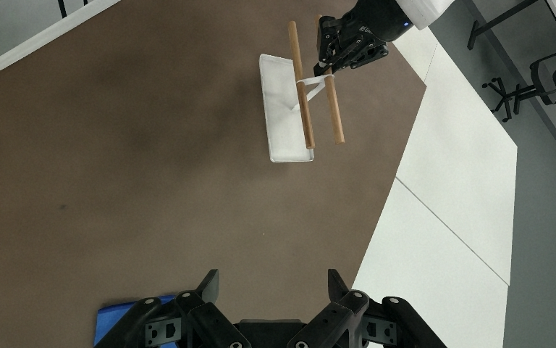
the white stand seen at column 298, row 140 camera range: 18.9 inches
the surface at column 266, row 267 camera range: 18.2 inches
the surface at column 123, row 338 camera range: 3.6 inches
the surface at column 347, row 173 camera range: 23.8 inches
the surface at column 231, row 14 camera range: 20.5 inches
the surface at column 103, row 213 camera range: 14.1 inches
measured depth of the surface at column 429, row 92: 34.7 inches
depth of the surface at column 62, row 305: 12.6 inches
